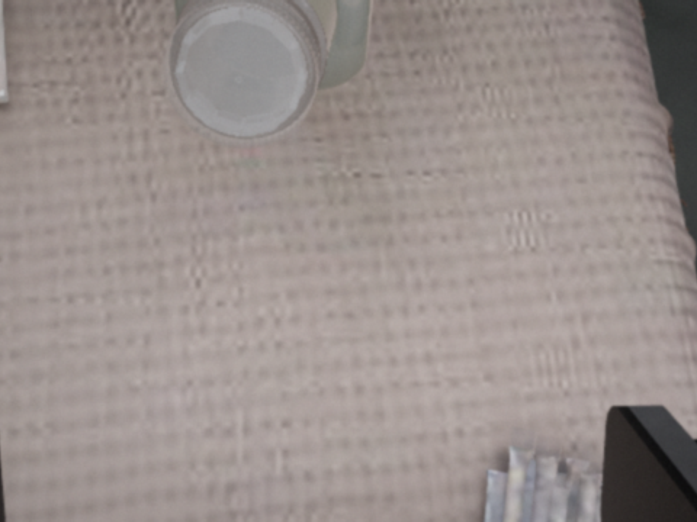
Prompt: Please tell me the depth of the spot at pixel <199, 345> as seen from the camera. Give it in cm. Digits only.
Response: 44.7

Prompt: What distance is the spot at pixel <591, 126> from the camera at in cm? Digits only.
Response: 50.2

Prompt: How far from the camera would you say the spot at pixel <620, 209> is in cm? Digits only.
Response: 48.2

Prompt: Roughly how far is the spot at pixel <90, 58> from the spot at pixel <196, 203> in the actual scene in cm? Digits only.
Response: 9.8

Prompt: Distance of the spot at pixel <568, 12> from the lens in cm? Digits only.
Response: 53.2

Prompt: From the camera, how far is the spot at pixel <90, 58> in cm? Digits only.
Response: 51.1

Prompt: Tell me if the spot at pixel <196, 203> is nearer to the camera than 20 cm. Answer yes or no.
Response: No.

